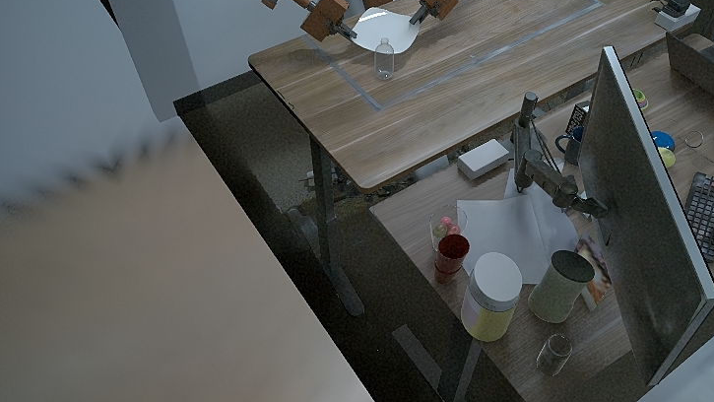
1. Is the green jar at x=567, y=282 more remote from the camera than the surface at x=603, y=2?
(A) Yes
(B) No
B
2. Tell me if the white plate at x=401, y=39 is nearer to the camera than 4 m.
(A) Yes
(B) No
A
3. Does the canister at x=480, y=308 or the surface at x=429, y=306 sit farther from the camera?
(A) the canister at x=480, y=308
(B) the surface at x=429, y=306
B
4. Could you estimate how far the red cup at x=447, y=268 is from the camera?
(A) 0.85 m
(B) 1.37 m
B
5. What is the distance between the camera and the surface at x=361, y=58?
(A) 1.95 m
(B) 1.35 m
A
